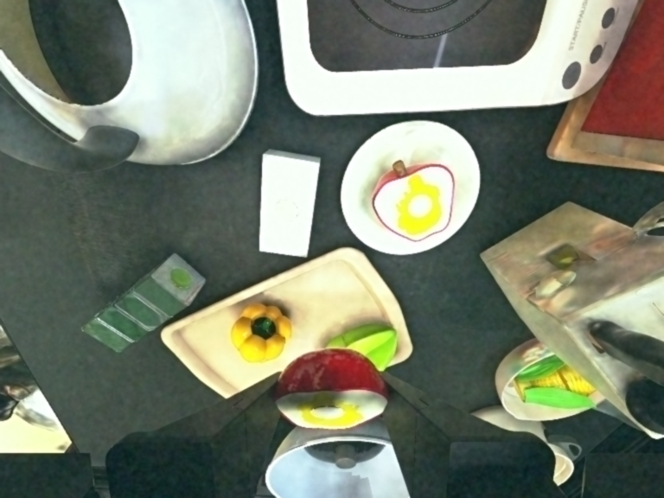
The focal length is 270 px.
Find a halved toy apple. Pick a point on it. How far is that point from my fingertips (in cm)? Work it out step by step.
Where the fingertips would meet: pixel (334, 377), depth ≈ 14.4 cm
Halved toy apple: pixel (304, 387), depth ≈ 11.4 cm
Forward = object depth − fingertip depth = 11.4 − 14.4 = -3.0 cm
Right of the fingertips ≈ -1.3 cm
Down from the fingertips ≈ -1.0 cm
Total distance = √(forward² + right² + down²) = √((-3.0)² + (-1.3)² + (-1.0)²) = 3.4 cm
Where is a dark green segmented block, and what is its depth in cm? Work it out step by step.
Location: (181, 285)
Edge pixels: (152, 269), (190, 303)
Size in pixels = √((190 − 152)² + (303 − 269)²) = 51 px
Physical size ≈ 3.8 cm
Distance = focal length × physical size ÷ size in pixels = 270 × 3.8 ÷ 51 = 20.1 cm
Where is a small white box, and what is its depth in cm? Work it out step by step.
Location: (291, 191)
Edge pixels: (279, 253), (292, 153)
Size in pixels = √((292 − 279)² + (253 − 153)²) = 101 px
Physical size ≈ 7.3 cm
Distance = focal length × physical size ÷ size in pixels = 270 × 7.3 ÷ 101 = 19.5 cm
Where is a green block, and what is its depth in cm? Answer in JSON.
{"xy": [119, 325], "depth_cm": 21.9}
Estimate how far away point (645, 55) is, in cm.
14.1
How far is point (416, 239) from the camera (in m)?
0.194
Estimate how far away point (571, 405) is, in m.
0.255
